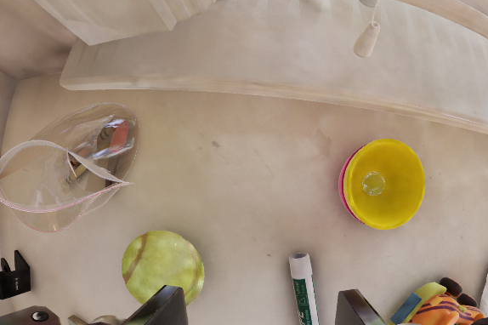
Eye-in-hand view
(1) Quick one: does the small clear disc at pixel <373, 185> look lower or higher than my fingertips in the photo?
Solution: The small clear disc at pixel <373, 185> is higher in the photo.
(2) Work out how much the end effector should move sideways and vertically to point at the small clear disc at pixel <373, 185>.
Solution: You'd go 79 mm right and 49 mm up.
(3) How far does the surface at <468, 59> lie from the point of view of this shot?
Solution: Roughly 117 mm from the viewpoint.
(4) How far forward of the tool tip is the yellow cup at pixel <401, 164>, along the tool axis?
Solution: About 64 mm.
